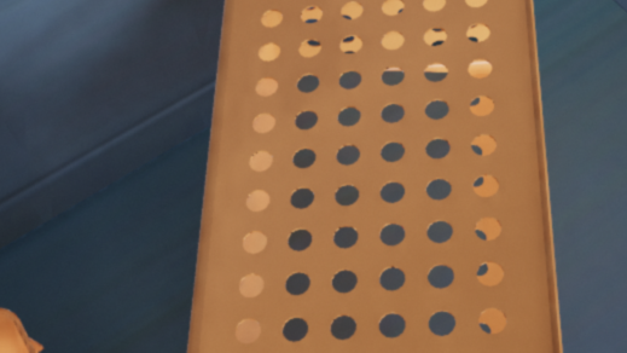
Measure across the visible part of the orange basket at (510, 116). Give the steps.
Real size ≈ 11.5 cm
Edge pixels: (215, 91), (540, 91)
Size in the image = 540 − 215 = 325 px
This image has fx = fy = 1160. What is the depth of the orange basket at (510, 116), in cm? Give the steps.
Distance = focal length × real size / size in the image = 1160 × 11.5 / 325 = 41.0 cm
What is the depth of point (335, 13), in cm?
42.6
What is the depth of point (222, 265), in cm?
37.7
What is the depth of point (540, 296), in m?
0.347
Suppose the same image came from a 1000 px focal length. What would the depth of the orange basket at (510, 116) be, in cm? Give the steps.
Distance = focal length × real size / size in the image = 1000 × 11.5 / 325 = 35.4 cm
